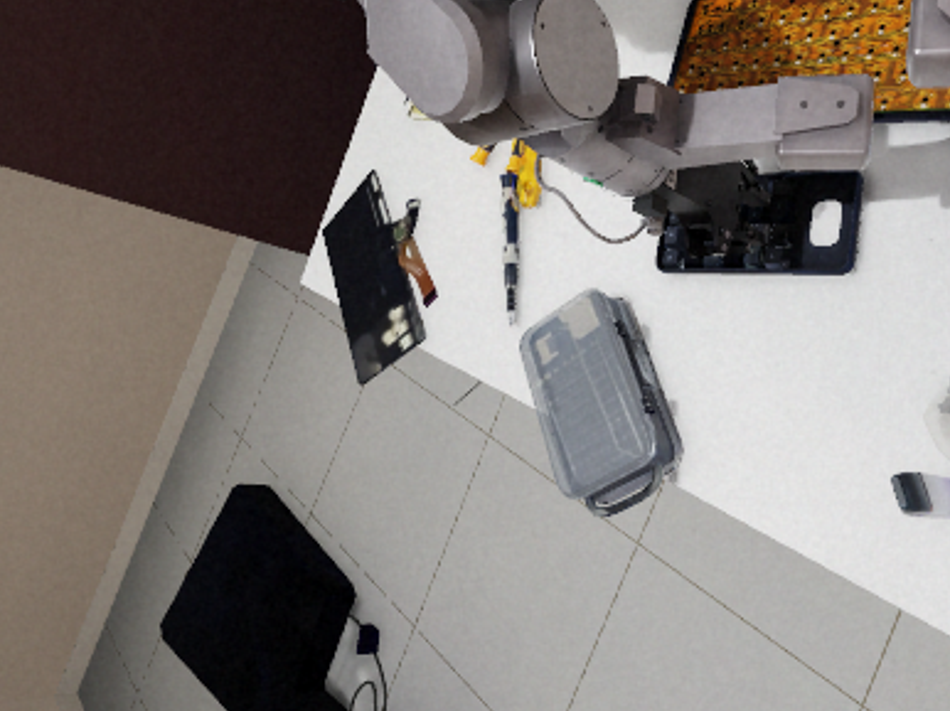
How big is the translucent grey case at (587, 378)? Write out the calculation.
True size: about 17.7 cm
Edges: (561, 305), (634, 504)
Apparent size = sqrt((634 - 561)^2 + (504 - 305)^2) = 212 px
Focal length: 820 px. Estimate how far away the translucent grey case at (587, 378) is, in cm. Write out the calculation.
Distance from the camera = focal length * true size / apparent size = 820 * 17.7 / 212 = 68.5 cm
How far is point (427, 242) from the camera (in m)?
0.925
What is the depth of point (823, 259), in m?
0.608
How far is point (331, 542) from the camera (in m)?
2.089
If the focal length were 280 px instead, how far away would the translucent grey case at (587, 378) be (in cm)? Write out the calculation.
Distance from the camera = focal length * true size / apparent size = 280 * 17.7 / 212 = 23.4 cm
